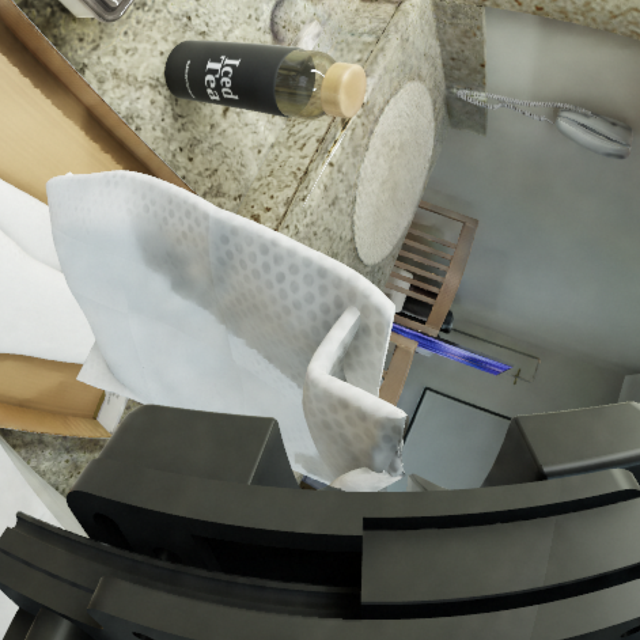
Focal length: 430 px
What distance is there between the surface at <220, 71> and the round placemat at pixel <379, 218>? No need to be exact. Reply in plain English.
The segment joining the surface at <220, 71> and the round placemat at pixel <379, 218> has a length of 50 centimetres.
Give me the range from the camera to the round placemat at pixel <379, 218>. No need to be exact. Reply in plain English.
The distance between the lens and the round placemat at pixel <379, 218> is 81 centimetres.
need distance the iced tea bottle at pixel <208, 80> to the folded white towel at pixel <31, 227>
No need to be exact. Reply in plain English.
The folded white towel at pixel <31, 227> lies at a distance from the iced tea bottle at pixel <208, 80> of about 22 centimetres.
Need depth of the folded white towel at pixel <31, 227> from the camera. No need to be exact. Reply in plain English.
The camera is separated from the folded white towel at pixel <31, 227> by 33 centimetres.
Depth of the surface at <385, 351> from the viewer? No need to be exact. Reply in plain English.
The camera depth at the surface at <385, 351> is 14 centimetres.
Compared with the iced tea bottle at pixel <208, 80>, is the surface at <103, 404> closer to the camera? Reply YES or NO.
NO
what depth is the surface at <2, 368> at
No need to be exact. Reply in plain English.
Looking through the camera, the surface at <2, 368> is about 37 centimetres away.
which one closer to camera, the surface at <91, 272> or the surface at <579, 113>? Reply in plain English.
In this photo, of the surface at <91, 272> and the surface at <579, 113>, the one closer to the camera is the surface at <91, 272>.
